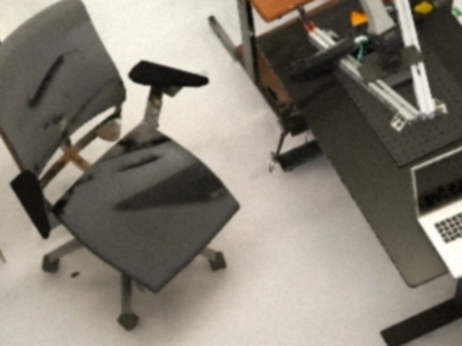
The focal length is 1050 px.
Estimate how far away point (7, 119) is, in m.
3.27
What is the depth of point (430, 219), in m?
3.01
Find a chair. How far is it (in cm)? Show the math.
Position in the image: (51, 57)
Opposite edges: (56, 3), (168, 282)
Size in the image = √((168 − 56)² + (282 − 3)²) = 301 px
Real size ≈ 94.9 cm
Distance = focal length × real size / size in the image = 1050 × 94.9 / 301 = 331.0 cm
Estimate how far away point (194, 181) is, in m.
3.47
